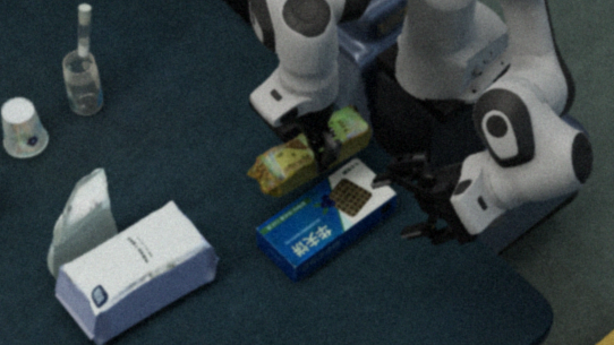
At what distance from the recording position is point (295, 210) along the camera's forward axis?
2.61m

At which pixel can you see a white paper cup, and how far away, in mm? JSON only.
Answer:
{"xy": [27, 143], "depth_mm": 2721}

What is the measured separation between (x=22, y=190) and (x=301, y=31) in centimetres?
64.4

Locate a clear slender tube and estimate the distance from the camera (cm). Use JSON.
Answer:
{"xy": [84, 26], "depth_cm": 266.8}

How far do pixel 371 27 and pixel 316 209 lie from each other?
436 millimetres

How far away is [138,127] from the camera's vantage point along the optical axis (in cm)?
277.8

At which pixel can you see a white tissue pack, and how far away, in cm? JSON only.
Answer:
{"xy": [156, 269], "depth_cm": 248.7}

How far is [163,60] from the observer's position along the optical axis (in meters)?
2.86

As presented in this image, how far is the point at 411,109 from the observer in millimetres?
2812

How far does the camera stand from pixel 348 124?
2594mm

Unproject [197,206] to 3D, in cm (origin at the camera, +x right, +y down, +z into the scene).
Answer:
(-17.7, 5.5, 268.1)

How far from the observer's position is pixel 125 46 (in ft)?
9.45

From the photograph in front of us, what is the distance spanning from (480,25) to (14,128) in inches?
30.88

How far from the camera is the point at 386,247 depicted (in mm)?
2629

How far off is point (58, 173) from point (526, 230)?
1085mm

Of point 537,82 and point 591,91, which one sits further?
point 591,91

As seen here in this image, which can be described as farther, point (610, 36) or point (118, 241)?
point (610, 36)

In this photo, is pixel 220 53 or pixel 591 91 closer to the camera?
pixel 220 53

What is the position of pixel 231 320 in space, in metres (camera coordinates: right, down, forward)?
(-0.116, 0.229, 2.554)

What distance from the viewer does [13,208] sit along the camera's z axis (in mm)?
2684
